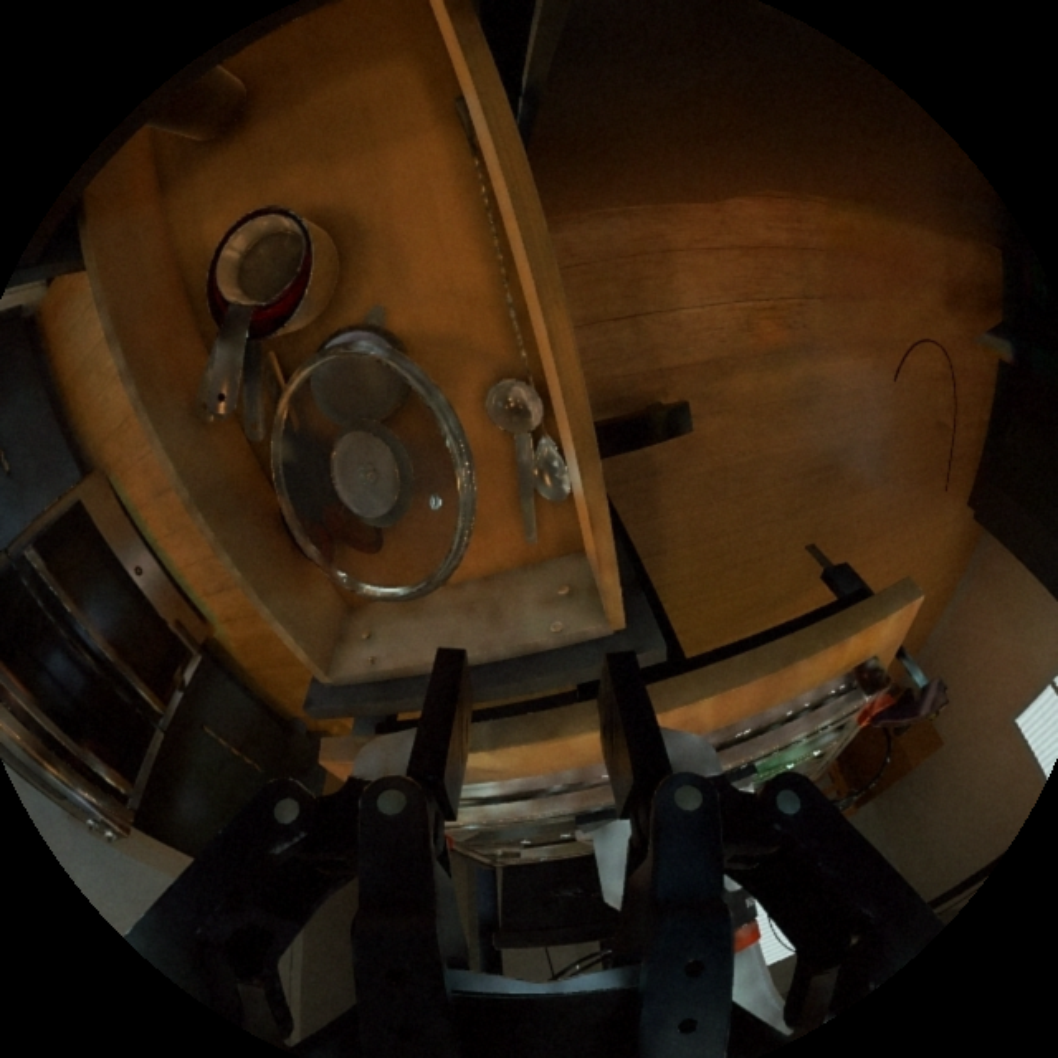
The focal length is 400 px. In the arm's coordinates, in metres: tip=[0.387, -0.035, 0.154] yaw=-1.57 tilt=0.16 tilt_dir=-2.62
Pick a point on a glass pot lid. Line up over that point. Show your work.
Glass pot lid: pixel (333, 443)
Spot straight below the gripper: (508, 417)
Error right in the picture ≈ -0.120 m
Error up in the picture ≈ 0.000 m
Picture right, in the arm's axes = (cos(yaw), sin(yaw)) = (cos(-1.57), sin(-1.57)) = (0.001, -1.000)
Picture up, in the arm's axes = (-sin(yaw), cos(yaw)) = (1.000, 0.001)
Move = error right × picture right + error up × picture up = -0.120 × (0.001, -1.000) + 0.000 × (1.000, 0.001) = (0.000, 0.120) m
New position = tip + move = (0.387, -0.035) + (0.000, 0.120) = (0.387, 0.085) m
Distance to move = √(0.000² + 0.120²) = 0.120 m
Lined up already (within 0.02 m)? 0.120 ≥ 0.02, so no
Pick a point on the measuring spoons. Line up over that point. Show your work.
Measuring spoons: pixel (524, 409)
Spot straight below the gripper: (508, 417)
Error right in the picture ≈ 0.012 m
Error up in the picture ≈ 0.006 m
Picture right, in the arm's axes = (cos(yaw), sin(yaw)) = (cos(-1.57), sin(-1.57)) = (0.001, -1.000)
Picture up, in the arm's axes = (-sin(yaw), cos(yaw)) = (1.000, 0.001)
Move = error right × picture right + error up × picture up = 0.012 × (0.001, -1.000) + 0.006 × (1.000, 0.001) = (0.006, -0.012) m
New position = tip + move = (0.387, -0.035) + (0.006, -0.012) = (0.393, -0.047) m
Distance to move = √(0.006² + (-0.012)²) = 0.013 m
Lined up already (within 0.02 m)? 0.013 < 0.02, so yes
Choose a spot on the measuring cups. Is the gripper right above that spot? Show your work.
Measuring cups: pixel (247, 271)
Spot straight below the gripper: (508, 417)
Error right in the picture ≈ -0.168 m
Error up in the picture ≈ 0.127 m
Picture right, in the arm's axes = (cos(yaw), sin(yaw)) = (cos(-1.57), sin(-1.57)) = (0.001, -1.000)
Picture up, in the arm's axes = (-sin(yaw), cos(yaw)) = (1.000, 0.001)
Move = error right × picture right + error up × picture up = -0.168 × (0.001, -1.000) + 0.127 × (1.000, 0.001) = (0.127, 0.168) m
New position = tip + move = (0.387, -0.035) + (0.127, 0.168) = (0.514, 0.133) m
Distance to move = √(0.127² + 0.168²) = 0.211 m
Lined up (within 0.02 m)? 0.211 ≥ 0.02, so no
